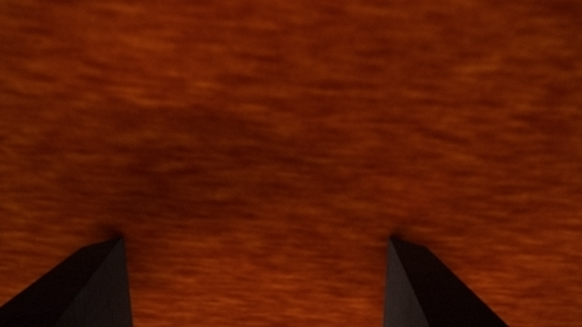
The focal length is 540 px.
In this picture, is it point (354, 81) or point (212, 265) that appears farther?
point (212, 265)

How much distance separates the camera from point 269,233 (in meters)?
0.12

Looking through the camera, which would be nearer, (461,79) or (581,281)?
(461,79)

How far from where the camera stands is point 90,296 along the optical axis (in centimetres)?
9.6

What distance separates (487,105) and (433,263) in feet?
0.10

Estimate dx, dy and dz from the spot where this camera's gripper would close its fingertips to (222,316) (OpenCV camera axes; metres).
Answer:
(-0.009, 0.010, 0.015)

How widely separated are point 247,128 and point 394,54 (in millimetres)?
29

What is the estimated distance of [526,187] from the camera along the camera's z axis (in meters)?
0.11

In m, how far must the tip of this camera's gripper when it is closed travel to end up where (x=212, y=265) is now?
0.01

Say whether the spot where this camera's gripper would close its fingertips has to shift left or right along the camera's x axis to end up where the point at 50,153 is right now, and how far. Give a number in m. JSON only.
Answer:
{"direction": "left", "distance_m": 0.038}

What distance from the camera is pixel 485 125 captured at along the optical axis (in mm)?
99

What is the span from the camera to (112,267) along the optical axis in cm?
10.8

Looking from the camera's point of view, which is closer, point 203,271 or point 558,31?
point 558,31

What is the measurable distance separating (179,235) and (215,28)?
0.160ft

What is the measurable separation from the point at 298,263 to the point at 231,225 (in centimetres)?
1.9

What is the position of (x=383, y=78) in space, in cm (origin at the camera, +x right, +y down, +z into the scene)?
(1.6, -1.5, 9.3)

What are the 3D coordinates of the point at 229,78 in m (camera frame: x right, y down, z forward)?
(-0.010, -0.015, 0.093)

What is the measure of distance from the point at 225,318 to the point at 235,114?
0.197ft

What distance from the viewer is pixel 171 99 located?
9.5 centimetres

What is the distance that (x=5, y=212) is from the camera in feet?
0.37

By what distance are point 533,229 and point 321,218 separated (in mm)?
46

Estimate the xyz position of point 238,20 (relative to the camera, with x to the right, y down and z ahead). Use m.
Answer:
(-0.008, -0.023, 0.086)

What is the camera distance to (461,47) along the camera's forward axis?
0.09 m

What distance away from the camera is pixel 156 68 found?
0.09m
